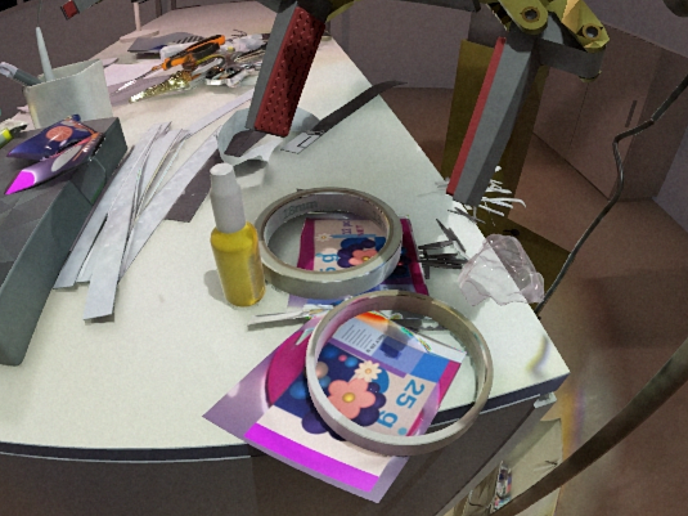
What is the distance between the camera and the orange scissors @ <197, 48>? 52.8 cm
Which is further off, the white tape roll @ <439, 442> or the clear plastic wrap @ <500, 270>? The clear plastic wrap
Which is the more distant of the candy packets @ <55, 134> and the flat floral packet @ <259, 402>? The candy packets
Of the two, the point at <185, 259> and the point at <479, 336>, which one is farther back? The point at <185, 259>
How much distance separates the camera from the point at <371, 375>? 18.2 cm
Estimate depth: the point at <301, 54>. 15.8 cm
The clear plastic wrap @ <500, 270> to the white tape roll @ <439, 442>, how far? 9.7 cm
